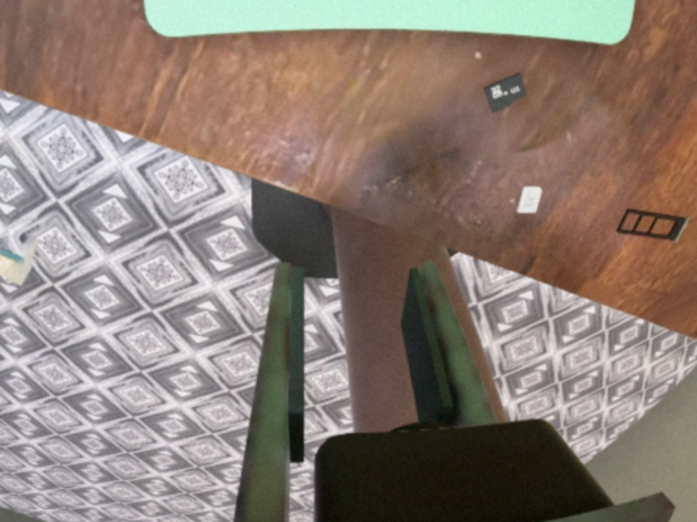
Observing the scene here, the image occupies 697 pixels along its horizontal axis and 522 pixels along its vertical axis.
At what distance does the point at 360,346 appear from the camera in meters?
0.60

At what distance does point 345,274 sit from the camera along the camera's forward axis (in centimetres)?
71.9

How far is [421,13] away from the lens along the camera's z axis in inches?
5.57

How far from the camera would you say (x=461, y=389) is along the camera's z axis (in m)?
0.09

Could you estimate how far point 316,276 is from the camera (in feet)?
3.64

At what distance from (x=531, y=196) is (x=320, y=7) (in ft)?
0.38

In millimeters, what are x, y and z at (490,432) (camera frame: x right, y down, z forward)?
(13, 16, 43)

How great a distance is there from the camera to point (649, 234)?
0.720ft

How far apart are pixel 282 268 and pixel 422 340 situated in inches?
1.47

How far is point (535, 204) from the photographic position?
0.20 metres

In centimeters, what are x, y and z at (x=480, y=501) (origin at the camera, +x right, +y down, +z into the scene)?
(1.0, 1.8, 3.4)

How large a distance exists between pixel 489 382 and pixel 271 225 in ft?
2.00

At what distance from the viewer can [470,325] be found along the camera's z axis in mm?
607

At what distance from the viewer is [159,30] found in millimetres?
136

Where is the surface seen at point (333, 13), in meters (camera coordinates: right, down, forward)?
(-0.004, -0.075, 0.139)
